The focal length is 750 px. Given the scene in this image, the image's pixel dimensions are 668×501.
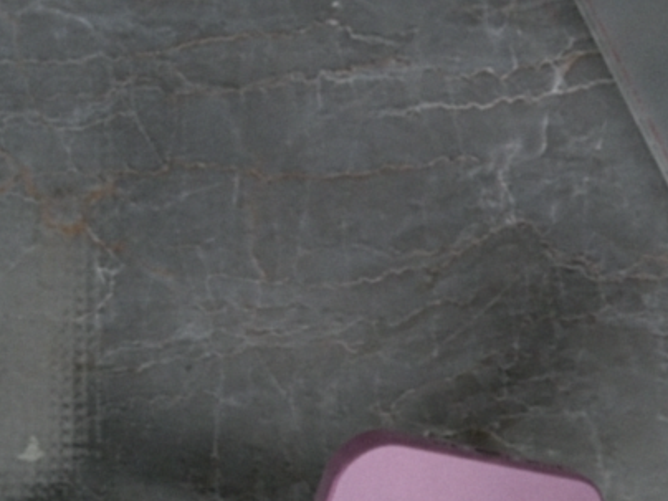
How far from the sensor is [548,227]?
0.241 metres

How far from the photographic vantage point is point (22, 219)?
0.289 m

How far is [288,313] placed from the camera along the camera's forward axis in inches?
10.42

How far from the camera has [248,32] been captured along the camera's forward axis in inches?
10.46

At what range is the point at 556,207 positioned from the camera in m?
0.240

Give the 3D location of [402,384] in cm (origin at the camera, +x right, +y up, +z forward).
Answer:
(2.5, -4.7, 25.5)

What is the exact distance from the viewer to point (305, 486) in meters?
0.265

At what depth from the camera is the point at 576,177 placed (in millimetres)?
239

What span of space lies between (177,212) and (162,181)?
1.2 centimetres

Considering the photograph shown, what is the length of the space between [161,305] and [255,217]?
4.7 cm

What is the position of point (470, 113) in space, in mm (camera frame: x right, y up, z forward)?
(46, 44, 247)

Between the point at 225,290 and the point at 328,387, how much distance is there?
1.95 inches

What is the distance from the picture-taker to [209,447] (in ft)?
0.897

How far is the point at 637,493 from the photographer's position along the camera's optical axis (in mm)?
234

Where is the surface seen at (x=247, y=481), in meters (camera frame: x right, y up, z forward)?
(-0.030, -0.085, 0.270)
